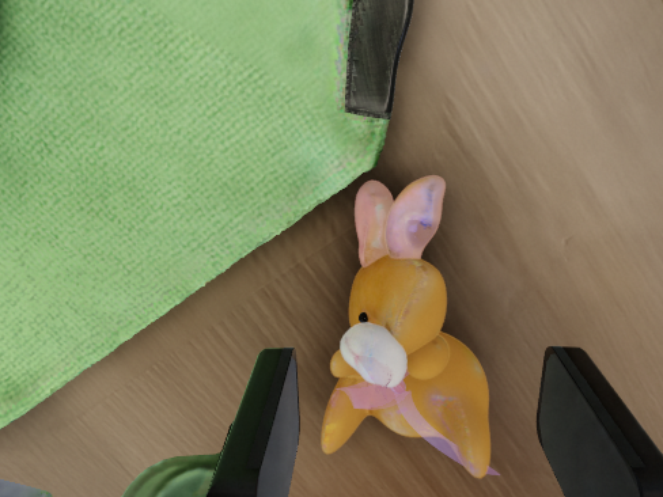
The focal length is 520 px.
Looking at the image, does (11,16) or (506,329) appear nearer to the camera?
(11,16)

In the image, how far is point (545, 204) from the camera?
0.519 ft

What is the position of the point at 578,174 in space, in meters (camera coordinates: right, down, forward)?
(0.077, -0.023, 0.154)

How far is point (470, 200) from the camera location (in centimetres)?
15.9

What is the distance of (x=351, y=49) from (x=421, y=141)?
0.111 feet

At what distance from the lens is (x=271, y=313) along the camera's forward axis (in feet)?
0.579

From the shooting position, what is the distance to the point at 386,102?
14.7cm

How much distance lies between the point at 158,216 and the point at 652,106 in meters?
0.154

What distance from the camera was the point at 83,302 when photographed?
0.577 feet

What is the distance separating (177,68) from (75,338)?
0.097m

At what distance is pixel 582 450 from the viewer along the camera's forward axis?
8.4cm

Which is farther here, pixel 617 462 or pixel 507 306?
pixel 507 306

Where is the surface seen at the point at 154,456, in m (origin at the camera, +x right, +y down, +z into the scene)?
(-0.065, 0.077, 0.199)

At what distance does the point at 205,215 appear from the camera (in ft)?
0.533

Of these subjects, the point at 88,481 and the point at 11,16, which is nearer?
the point at 11,16

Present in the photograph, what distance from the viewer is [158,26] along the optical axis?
147mm

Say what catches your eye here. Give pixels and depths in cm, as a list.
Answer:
- orange plush toy [404,321]: 13.9 cm
